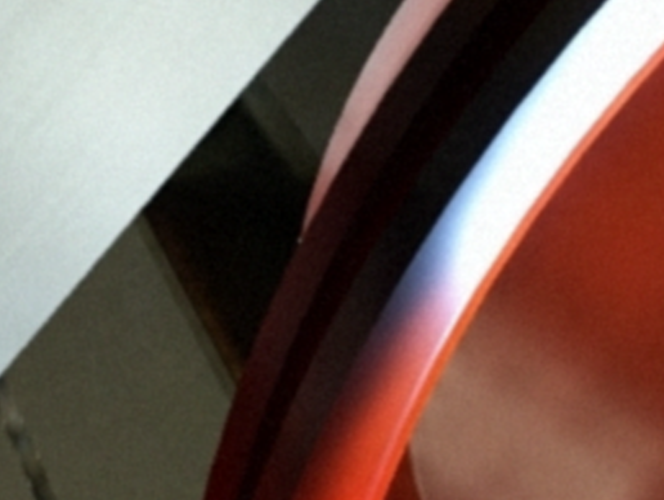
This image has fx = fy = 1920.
### Along the viewing direction, how far away is point (91, 204)?
Roughly 304 mm from the viewpoint.

### Could you work out the distance between point (660, 279) and point (423, 117)?
Around 70 mm.

### Depth to point (562, 351), please.
About 173 mm.

### Let me know the depth of point (227, 117).
It's about 855 mm away.

